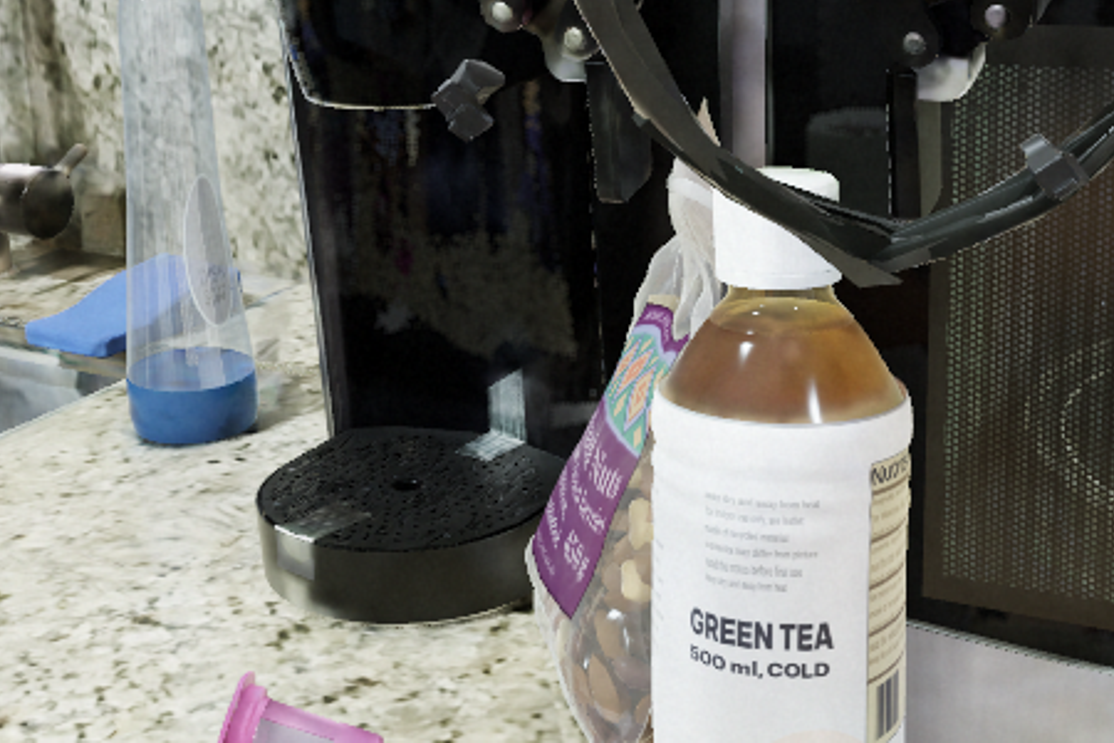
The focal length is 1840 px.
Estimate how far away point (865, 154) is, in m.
0.47
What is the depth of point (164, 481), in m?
0.83
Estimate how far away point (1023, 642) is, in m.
0.48
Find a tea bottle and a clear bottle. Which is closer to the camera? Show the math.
Tea bottle: at (798, 650), depth ~ 44.3 cm
Clear bottle: at (204, 338), depth ~ 86.5 cm
Depths: 44.3 < 86.5
Closer to the camera: tea bottle
